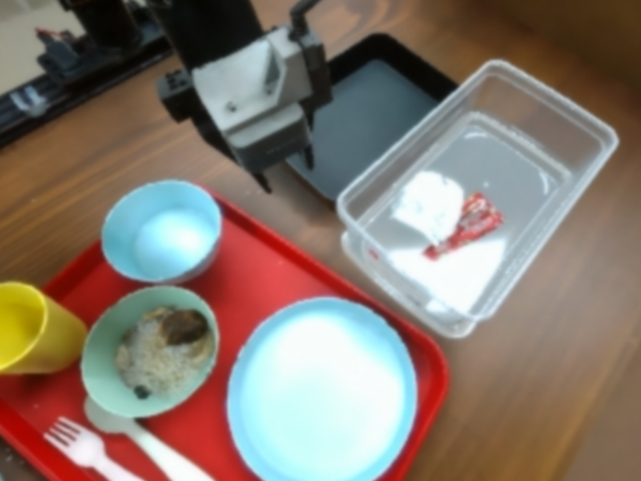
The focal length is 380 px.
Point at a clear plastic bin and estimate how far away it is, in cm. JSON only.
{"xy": [492, 120], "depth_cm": 54.9}
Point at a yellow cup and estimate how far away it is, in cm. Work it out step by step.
Pixel: (4, 326)
Opposite edges: (13, 283), (15, 372)
Size in the image = sqrt((15 - 13)^2 + (372 - 283)^2) = 89 px
Real size: about 7.9 cm
Depth = focal length * real size / size in the image = 380 * 7.9 / 89 = 33.7 cm
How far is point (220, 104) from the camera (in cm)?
19.9
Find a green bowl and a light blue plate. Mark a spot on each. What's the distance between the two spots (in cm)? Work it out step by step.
Green bowl: pixel (134, 306), depth: about 38.8 cm
Light blue plate: pixel (338, 404), depth: about 39.4 cm
Difference across the image: about 23.0 cm
Depth difference = 39.4 - 38.8 = 0.6 cm
Distance = sqrt(difference across the image^2 + depth difference^2) = sqrt(23.0^2 + 0.6^2) = 23.0 cm
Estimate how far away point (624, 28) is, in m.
0.601
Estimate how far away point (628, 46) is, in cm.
61.3
